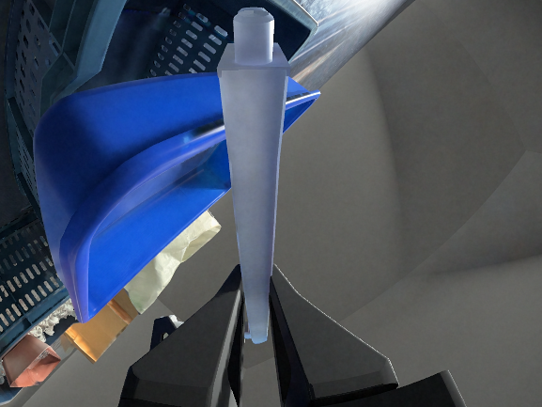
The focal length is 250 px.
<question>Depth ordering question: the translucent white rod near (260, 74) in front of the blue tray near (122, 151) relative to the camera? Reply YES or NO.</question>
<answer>YES</answer>
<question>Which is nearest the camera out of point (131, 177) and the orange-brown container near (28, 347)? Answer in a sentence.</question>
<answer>Pretty sure it's point (131, 177).</answer>
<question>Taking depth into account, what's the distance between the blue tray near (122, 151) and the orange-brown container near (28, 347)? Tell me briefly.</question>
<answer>Close to 49.8 cm.</answer>
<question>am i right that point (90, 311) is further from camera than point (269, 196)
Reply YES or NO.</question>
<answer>YES</answer>
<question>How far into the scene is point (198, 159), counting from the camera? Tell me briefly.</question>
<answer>Looks like 48.4 cm.</answer>
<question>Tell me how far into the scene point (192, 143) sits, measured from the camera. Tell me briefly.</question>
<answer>Maybe 10.7 cm.</answer>
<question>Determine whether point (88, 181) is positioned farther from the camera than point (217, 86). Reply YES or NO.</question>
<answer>NO</answer>
